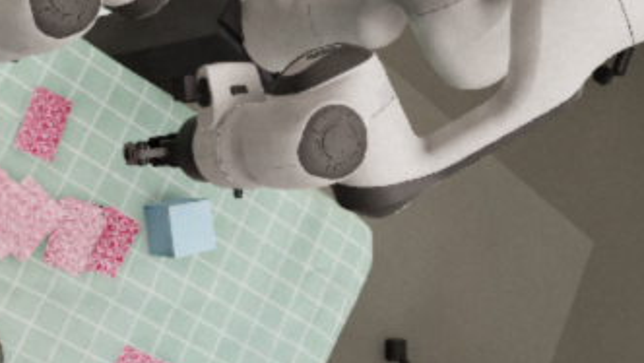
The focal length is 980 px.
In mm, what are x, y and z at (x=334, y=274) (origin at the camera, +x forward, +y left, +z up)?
(1573, -17, -146)

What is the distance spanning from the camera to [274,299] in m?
1.50

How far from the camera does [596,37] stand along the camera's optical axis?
916mm

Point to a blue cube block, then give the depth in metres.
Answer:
(177,231), 1.304 metres

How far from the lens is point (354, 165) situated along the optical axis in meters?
0.91

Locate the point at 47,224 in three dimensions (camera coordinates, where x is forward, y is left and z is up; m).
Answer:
(1.245, 0.356, -0.056)

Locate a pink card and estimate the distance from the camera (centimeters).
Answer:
(41, 121), 124.1 centimeters

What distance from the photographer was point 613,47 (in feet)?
3.05

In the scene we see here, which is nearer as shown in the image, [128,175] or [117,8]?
[117,8]

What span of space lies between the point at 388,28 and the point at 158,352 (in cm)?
54.3

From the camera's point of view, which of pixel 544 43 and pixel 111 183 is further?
pixel 111 183

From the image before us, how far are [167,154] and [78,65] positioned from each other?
0.30m

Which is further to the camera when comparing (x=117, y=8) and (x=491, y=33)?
(x=491, y=33)

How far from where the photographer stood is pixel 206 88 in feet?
3.25

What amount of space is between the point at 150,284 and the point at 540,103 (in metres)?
0.62

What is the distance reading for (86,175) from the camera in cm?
129.1

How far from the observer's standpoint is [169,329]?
1.38 metres

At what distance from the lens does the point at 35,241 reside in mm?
1235

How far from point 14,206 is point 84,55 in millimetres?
226
